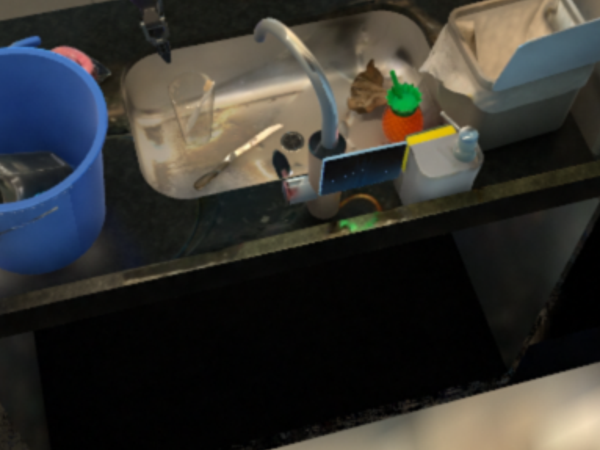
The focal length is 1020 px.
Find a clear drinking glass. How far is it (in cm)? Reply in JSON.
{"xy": [182, 91], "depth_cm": 184.4}
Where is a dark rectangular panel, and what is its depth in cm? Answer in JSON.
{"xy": [336, 168], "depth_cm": 138.0}
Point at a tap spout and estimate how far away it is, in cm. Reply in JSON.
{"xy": [306, 54], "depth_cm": 141.2}
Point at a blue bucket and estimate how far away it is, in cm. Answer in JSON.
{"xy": [61, 102], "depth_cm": 155.6}
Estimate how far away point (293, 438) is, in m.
2.357
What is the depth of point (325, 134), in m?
1.471
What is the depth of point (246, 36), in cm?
188.3
